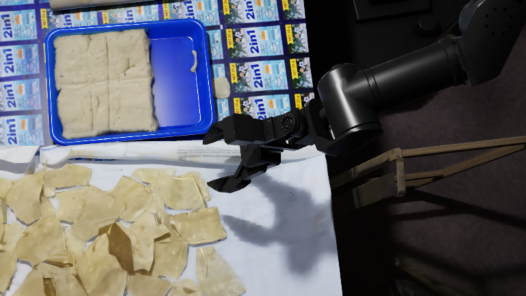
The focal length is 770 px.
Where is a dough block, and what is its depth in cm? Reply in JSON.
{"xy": [107, 93], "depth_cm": 156.1}
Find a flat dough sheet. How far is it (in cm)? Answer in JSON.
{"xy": [195, 225], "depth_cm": 152.5}
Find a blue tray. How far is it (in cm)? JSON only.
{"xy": [189, 97], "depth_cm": 159.6}
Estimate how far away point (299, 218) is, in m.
1.553
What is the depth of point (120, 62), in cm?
158.1
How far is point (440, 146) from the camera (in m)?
1.710
